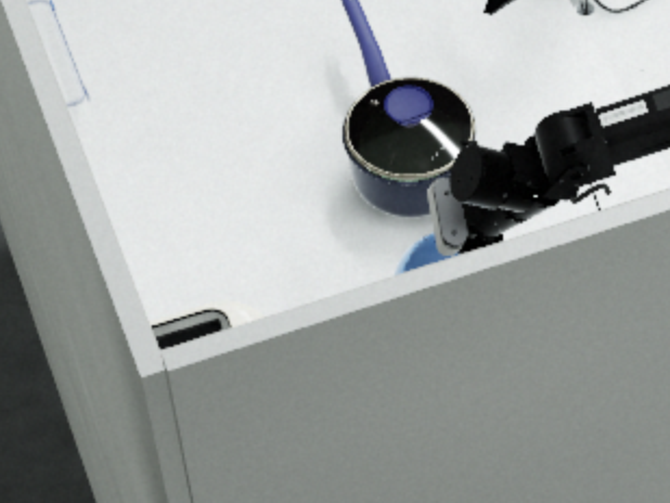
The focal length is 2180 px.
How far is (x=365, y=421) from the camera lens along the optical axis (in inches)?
59.31

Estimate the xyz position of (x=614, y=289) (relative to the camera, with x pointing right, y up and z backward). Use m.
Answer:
(0.191, -0.026, -1.486)

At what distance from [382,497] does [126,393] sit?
199 mm

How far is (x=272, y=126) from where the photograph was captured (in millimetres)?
2784

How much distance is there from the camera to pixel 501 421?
157.2 centimetres

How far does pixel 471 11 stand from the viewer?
288.4 centimetres

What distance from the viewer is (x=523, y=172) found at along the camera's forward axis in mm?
2288

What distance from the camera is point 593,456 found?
166.0 centimetres

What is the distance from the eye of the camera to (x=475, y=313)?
4.753 feet

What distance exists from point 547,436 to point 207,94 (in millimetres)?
1296

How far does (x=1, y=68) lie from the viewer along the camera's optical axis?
1.872m

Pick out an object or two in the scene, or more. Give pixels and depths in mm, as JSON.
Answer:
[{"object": "dark blue saucepan", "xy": [404, 194], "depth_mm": 2636}, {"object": "pot lid", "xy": [404, 122], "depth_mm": 2613}]

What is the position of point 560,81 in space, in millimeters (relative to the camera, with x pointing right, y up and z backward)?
(291, 219, -2806)
